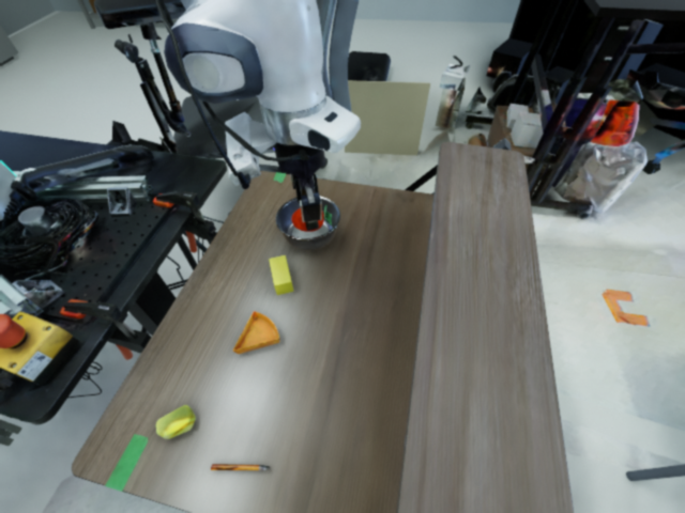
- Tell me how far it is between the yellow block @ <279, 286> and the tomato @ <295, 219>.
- 11.9 centimetres
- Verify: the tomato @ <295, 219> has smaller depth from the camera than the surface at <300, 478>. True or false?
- false
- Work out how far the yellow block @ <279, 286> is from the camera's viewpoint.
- 58.6 centimetres
